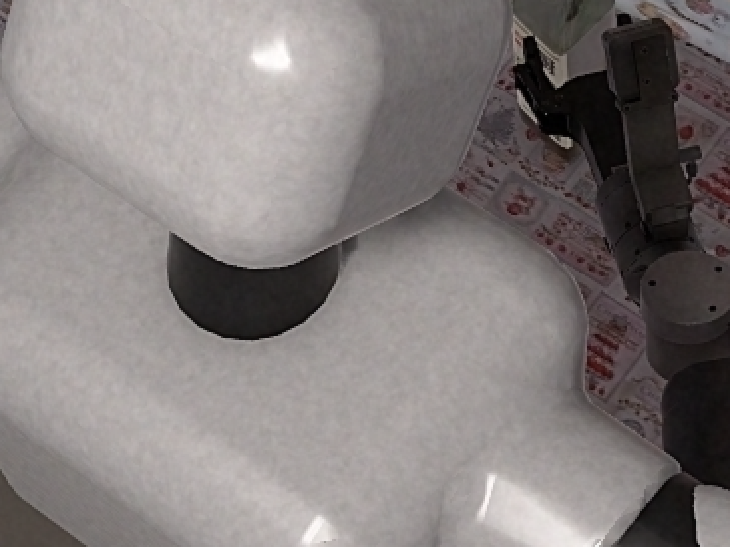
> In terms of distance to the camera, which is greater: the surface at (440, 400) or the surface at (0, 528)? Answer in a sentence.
Of the surface at (440, 400) and the surface at (0, 528), the more distant from the viewpoint is the surface at (0, 528).
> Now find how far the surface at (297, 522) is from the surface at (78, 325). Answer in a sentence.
The distance separating the surface at (78, 325) and the surface at (297, 522) is roughly 128 mm.
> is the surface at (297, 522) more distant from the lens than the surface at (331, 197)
yes
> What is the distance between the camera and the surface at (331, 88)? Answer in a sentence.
From the viewpoint of this photo, the surface at (331, 88) is 724 mm away.
